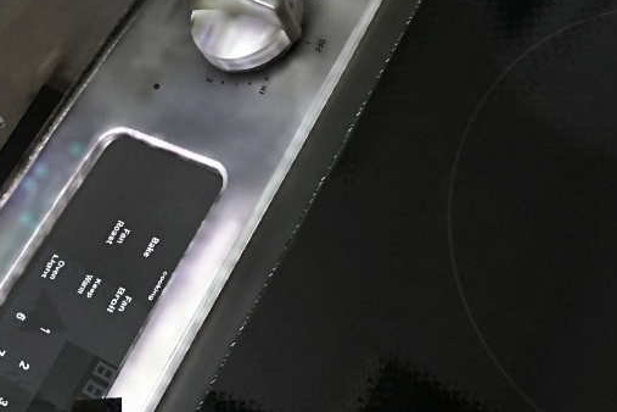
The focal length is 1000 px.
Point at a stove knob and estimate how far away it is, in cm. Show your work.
Pixel: (262, 21)
Edges: (191, 14), (301, 20)
Apparent size = sqrt((301 - 191)^2 + (20 - 14)^2) = 110 px
Actual size: about 5.2 cm
Depth = focal length * actual size / apparent size = 1000 * 5.2 / 110 = 47.3 cm
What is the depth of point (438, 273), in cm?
42.2
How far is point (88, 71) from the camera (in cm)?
61.6
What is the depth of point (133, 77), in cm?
48.1
